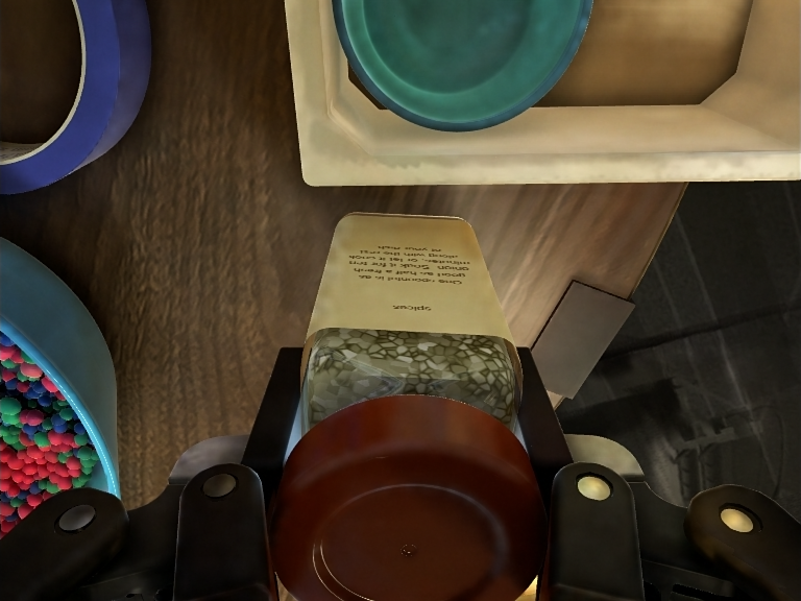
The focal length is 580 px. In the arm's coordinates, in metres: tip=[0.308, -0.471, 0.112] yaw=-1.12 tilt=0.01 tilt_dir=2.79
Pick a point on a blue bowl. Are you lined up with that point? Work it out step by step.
Blue bowl: at (53, 338)
Where the gripper would land: (406, 274)
Error right in the image ~ -0.103 m
Error up in the image ~ -0.010 m
Image right, in the arm's axes = (cos(yaw), sin(yaw)) = (cos(-1.12), sin(-1.12)) = (0.436, -0.900)
Image up, in the arm's axes = (-sin(yaw), cos(yaw)) = (0.900, 0.436)
Move = error right * image right + error up * image up = -0.103 * (0.436, -0.900) + (-0.010) * (0.900, 0.436) = (-0.054, 0.088) m
Target = tip + move = (0.308, -0.471) + (-0.054, 0.088) = (0.254, -0.383) m
Distance to move = sqrt((-0.054)**2 + 0.088**2) = 0.103 m
Lined up (within 0.02 m)? 0.103 >= 0.02, so no
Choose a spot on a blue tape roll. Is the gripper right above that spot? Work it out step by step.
Blue tape roll: at (102, 45)
Where the gripper would land: (406, 274)
Error right in the image ~ -0.083 m
Error up in the image ~ 0.066 m
Image right, in the arm's axes = (cos(yaw), sin(yaw)) = (cos(-1.12), sin(-1.12)) = (0.436, -0.900)
Image up, in the arm's axes = (-sin(yaw), cos(yaw)) = (0.900, 0.436)
Move = error right * image right + error up * image up = -0.083 * (0.436, -0.900) + 0.066 * (0.900, 0.436) = (0.023, 0.103) m
Target = tip + move = (0.308, -0.471) + (0.023, 0.103) = (0.331, -0.368) m
Distance to move = sqrt(0.023**2 + 0.103**2) = 0.106 m
Lined up (within 0.02 m)? 0.106 >= 0.02, so no
